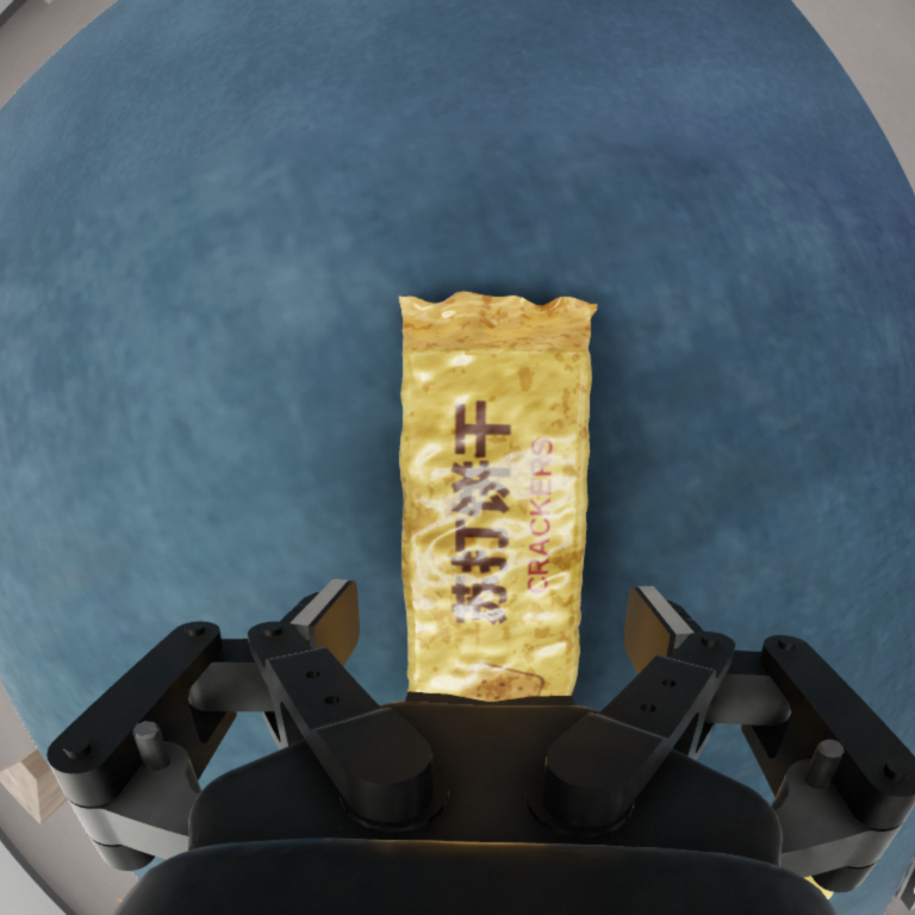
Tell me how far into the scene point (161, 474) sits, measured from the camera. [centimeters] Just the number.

17.7

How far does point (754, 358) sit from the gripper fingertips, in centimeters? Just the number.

13.9

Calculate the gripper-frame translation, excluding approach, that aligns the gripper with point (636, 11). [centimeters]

right: 7.3, up: 26.8

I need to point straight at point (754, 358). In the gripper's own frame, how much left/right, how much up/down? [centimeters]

right: 10.5, up: 8.6

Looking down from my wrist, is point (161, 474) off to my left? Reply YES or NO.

YES

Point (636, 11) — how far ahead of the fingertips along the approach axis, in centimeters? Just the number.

2.9

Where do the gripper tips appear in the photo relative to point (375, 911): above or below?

above

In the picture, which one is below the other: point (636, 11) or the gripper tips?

the gripper tips

